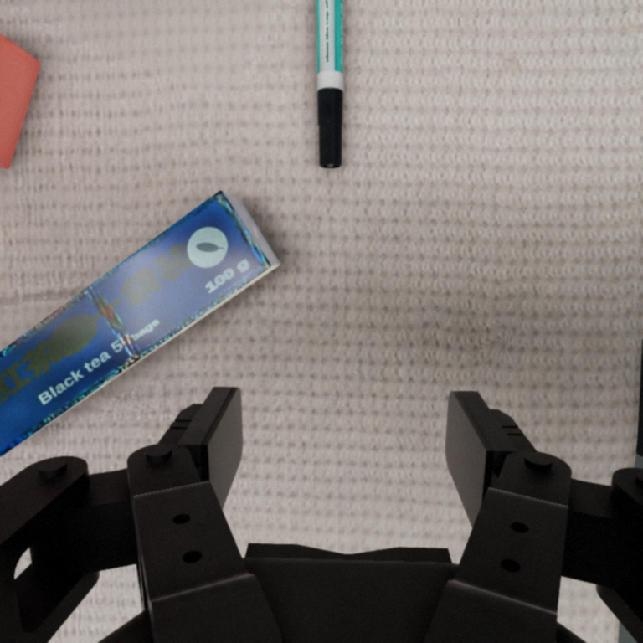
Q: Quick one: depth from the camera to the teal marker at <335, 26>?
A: 32.3 cm
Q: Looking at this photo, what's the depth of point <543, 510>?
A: 8.3 cm
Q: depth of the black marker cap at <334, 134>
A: 33.0 cm
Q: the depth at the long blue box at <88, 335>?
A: 31.2 cm
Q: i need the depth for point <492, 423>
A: 12.7 cm
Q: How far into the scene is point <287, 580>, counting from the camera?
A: 7.7 cm
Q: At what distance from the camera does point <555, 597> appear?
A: 6.6 cm
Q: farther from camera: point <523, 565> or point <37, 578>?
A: Point <37, 578>
